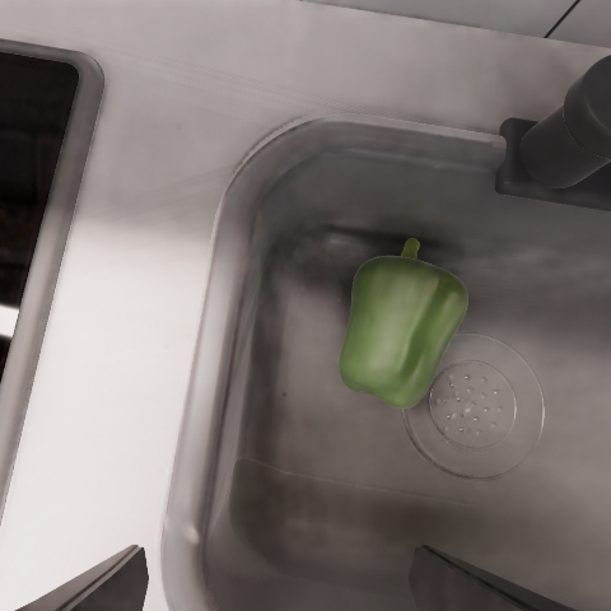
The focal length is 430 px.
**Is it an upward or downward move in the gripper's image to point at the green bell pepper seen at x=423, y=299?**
Up in the wrist-cam view.

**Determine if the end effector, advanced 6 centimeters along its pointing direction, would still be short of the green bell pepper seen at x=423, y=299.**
yes

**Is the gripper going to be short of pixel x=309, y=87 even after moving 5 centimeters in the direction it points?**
yes

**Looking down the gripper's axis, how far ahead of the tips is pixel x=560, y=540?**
About 6.6 centimeters, forward only.

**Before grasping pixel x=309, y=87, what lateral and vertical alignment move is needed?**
Roughly 1.5 centimeters to the right and 9.7 centimeters up.

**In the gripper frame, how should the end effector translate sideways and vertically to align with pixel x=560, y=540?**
The alignment correction needed for pixel x=560, y=540 in the end effector's frame is 12.9 centimeters to the right and 8.1 centimeters down.

